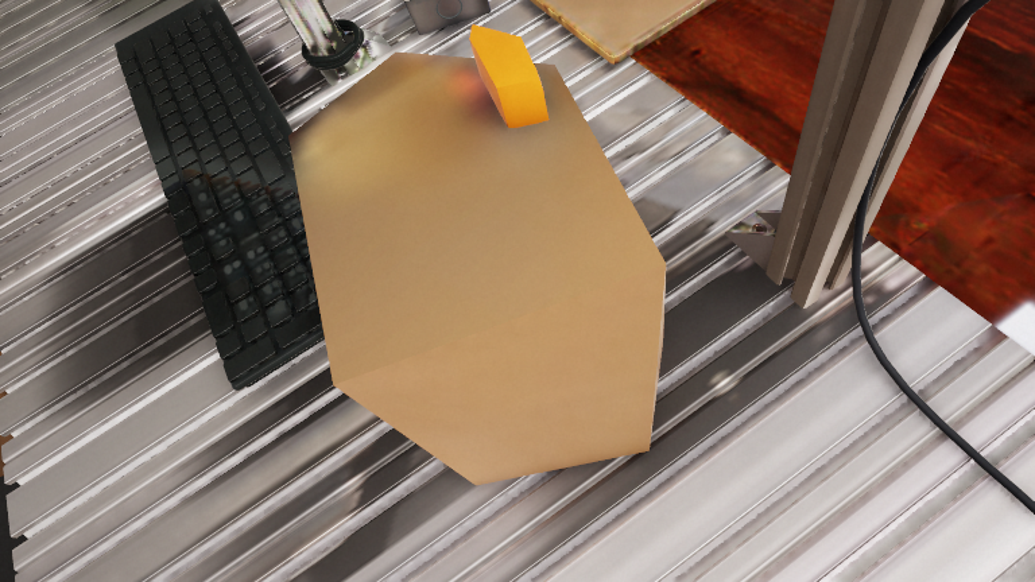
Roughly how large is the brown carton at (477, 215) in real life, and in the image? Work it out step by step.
Physical size ≈ 20.5 cm
Edges: (445, 55), (529, 475)
Size in the image = √((529 - 445)² + (475 - 55)²) = 428 px
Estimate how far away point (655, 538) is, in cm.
29.6
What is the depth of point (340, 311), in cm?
19.2
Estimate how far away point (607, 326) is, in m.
0.197
